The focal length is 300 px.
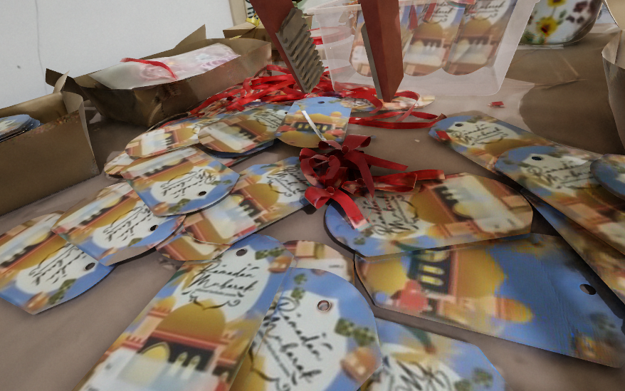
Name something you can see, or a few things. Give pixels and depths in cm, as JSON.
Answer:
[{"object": "gift tag", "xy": [110, 228], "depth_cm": 17.6}]

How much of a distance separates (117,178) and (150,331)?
164 millimetres

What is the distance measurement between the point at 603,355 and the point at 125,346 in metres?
0.17

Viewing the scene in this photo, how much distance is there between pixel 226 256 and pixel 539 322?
5.23 inches

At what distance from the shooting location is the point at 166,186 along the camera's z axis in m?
0.20

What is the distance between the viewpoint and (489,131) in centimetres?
22.5

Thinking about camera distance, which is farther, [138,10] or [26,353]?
[138,10]

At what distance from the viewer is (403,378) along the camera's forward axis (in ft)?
0.34

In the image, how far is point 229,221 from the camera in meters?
0.17

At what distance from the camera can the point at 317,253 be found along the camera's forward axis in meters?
0.15

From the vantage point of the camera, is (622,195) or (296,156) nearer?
(622,195)

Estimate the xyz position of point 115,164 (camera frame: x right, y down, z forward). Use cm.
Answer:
(-16.3, -2.5, 24.3)

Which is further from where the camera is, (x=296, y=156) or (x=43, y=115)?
(x=43, y=115)

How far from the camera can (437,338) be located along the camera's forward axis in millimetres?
112

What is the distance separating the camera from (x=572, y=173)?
0.17 metres

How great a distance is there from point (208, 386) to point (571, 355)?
11.9 centimetres

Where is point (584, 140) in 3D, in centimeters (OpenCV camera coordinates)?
(17.9, -3.6, 20.5)

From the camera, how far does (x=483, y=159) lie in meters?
0.20
